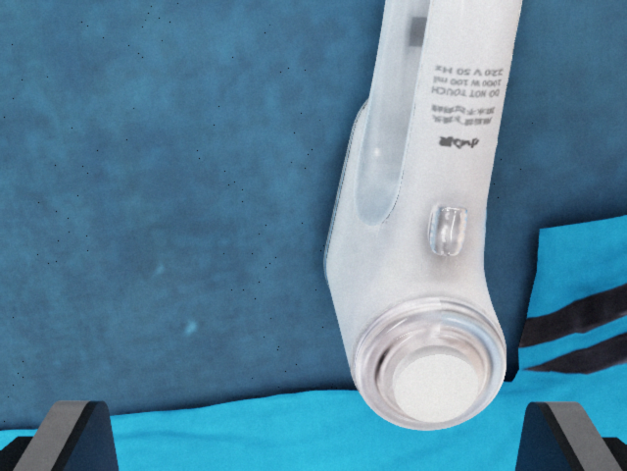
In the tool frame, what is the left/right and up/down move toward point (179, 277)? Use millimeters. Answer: left by 70 millimeters and down by 77 millimeters
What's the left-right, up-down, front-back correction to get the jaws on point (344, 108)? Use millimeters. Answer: right by 14 millimeters, up by 11 millimeters and forward by 205 millimeters
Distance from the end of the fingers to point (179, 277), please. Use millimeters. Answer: 229 millimeters
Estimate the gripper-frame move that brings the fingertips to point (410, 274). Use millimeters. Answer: right by 35 millimeters, down by 31 millimeters and forward by 120 millimeters
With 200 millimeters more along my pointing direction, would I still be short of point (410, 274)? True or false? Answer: false
